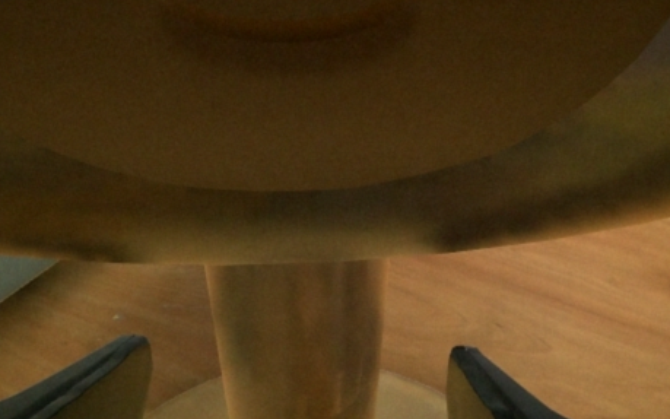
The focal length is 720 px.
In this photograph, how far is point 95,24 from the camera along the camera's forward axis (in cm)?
6.8

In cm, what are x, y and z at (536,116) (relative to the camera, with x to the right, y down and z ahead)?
(1.4, -0.7, 5.1)

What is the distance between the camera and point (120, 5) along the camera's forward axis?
0.236ft

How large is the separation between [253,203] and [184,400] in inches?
8.81

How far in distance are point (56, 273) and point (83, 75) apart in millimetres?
257

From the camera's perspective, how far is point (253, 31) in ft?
0.220

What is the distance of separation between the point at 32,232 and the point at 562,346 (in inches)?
10.71

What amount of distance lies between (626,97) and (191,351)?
0.862ft

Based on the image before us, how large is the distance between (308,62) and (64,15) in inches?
0.96

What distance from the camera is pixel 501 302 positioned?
0.286 m

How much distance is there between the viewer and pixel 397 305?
0.285 metres

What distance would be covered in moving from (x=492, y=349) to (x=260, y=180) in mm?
241

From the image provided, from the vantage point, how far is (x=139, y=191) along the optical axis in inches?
0.70

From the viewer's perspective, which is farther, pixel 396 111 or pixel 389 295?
pixel 389 295

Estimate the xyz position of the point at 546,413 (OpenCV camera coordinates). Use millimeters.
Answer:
(30, 29, 102)

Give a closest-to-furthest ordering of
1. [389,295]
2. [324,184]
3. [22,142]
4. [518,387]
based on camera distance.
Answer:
[22,142]
[324,184]
[518,387]
[389,295]

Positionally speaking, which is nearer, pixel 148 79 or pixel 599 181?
pixel 599 181

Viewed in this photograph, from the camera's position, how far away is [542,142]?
0.018 m

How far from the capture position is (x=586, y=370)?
0.263 meters

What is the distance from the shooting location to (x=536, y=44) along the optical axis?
0.207 feet

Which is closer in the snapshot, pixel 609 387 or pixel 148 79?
pixel 148 79

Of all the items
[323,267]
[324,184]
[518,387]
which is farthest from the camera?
[518,387]

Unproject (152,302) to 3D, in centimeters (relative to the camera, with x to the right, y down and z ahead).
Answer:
(-7.2, 3.7, 28.4)
